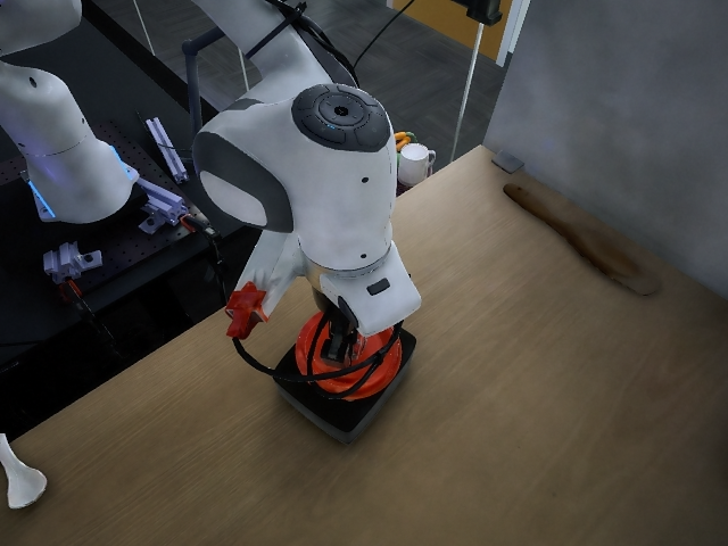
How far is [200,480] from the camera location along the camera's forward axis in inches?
23.11

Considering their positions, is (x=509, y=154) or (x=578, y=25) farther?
(x=509, y=154)

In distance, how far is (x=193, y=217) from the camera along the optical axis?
87.8cm

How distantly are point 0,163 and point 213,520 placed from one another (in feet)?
3.088

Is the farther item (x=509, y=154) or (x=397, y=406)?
(x=509, y=154)

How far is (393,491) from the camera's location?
584 mm

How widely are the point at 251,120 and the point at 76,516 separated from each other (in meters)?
0.545

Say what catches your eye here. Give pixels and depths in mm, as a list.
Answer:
- brown wooden stick [640,282]: 783 mm
- white spoon [22,480]: 579 mm
- white cup [410,167]: 1077 mm

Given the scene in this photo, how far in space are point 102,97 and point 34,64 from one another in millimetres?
285

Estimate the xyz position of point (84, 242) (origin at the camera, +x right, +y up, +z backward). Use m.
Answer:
(-0.542, 0.059, -0.873)

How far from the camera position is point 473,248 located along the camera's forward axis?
32.70 inches

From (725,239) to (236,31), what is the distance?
32.03 inches

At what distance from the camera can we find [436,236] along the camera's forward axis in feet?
2.778

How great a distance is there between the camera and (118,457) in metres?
0.601

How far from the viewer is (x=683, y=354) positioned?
2.333 feet

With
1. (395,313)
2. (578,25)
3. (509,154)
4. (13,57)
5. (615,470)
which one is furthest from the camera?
(13,57)

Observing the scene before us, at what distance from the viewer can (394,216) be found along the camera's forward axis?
87.4cm

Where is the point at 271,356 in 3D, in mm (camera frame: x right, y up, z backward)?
(-143, -129, -693)
